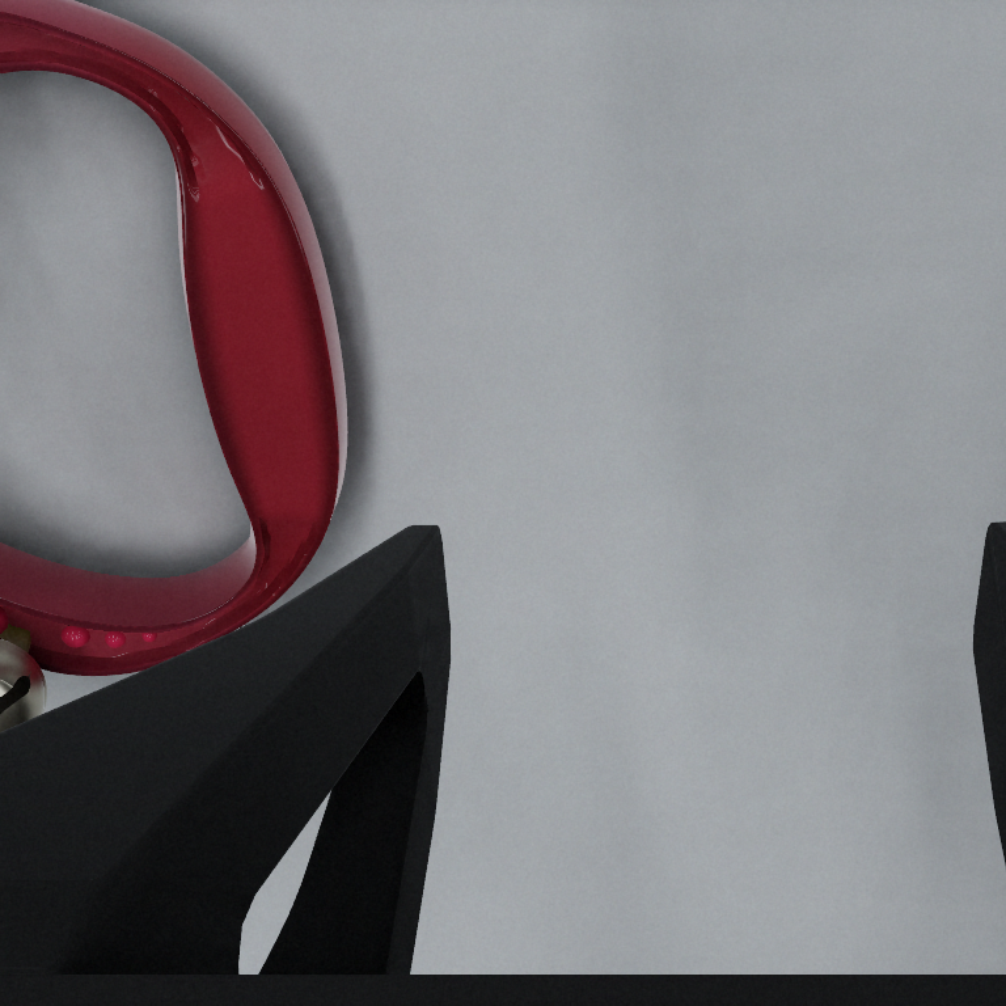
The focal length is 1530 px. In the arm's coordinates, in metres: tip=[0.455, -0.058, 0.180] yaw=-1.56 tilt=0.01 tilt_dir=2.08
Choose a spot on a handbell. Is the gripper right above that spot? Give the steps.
Handbell: pixel (237, 325)
Spot straight below the gripper: (705, 223)
Offset right in the picture ≈ -0.063 m
Offset up in the picture ≈ -0.008 m
Picture right, in the arm's axes = (cos(yaw), sin(yaw)) = (cos(-1.56), sin(-1.56)) = (0.011, -1.000)
Picture up, in the arm's axes = (-sin(yaw), cos(yaw)) = (1.000, 0.011)
Move = offset right * picture right + offset up * picture up = -0.063 * (0.011, -1.000) + (-0.008) * (1.000, 0.011) = (-0.009, 0.063) m
New position = tip + move = (0.455, -0.058) + (-0.009, 0.063) = (0.446, 0.005) m
Length of the move = sqrt((-0.009)^2 + 0.063^2) = 0.064 m
Lined up (within 0.02 m)? 0.064 >= 0.02, so no
